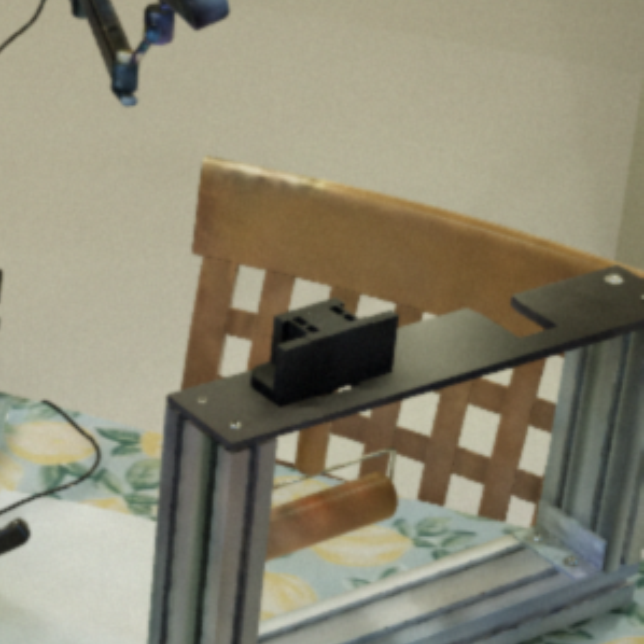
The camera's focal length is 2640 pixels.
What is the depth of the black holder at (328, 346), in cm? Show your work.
Actual size ≈ 10.7 cm
Opposite edges: (252, 370), (398, 325)
Size in the image = √((398 − 252)² + (370 − 325)²) = 153 px
Distance from the camera = focal length × actual size ÷ size in the image = 2640 × 10.7 ÷ 153 = 184.6 cm
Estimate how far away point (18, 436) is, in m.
2.33
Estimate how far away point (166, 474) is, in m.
1.87
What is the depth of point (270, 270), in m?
2.36
